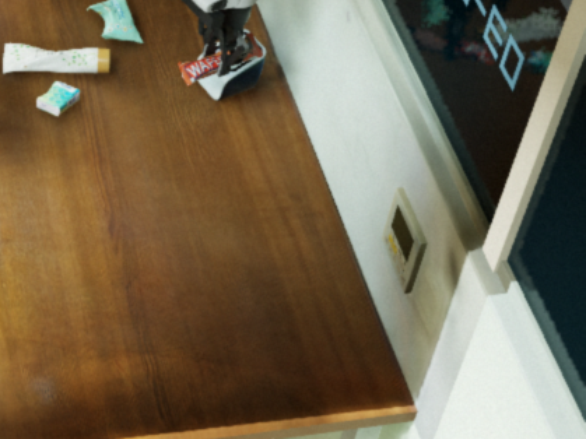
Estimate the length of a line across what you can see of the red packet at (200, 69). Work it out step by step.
Physical span ≈ 6.9 cm
Endpoints: (182, 74), (218, 65)
Apparent span = sqrt((218 - 182)^2 + (74 - 65)^2) = 37 px
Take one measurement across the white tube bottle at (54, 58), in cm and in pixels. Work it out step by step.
Physical span ≈ 20.7 cm
Endpoints: (3, 58), (110, 58)
Apparent span = 110 - 3 = 107 px
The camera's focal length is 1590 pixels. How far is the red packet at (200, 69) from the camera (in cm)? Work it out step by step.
Depth = focal length * physical span / apparent span = 1590 * 6.9 / 37 = 296.5 cm
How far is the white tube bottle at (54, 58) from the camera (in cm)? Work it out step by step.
Depth = focal length * physical span / apparent span = 1590 * 20.7 / 107 = 307.6 cm
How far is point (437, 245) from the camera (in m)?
2.41
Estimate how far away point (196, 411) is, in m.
2.50
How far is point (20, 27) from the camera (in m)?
3.13
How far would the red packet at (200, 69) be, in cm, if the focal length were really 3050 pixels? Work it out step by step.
Depth = focal length * physical span / apparent span = 3050 * 6.9 / 37 = 568.8 cm
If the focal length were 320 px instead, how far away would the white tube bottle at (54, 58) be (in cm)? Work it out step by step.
Depth = focal length * physical span / apparent span = 320 * 20.7 / 107 = 61.9 cm
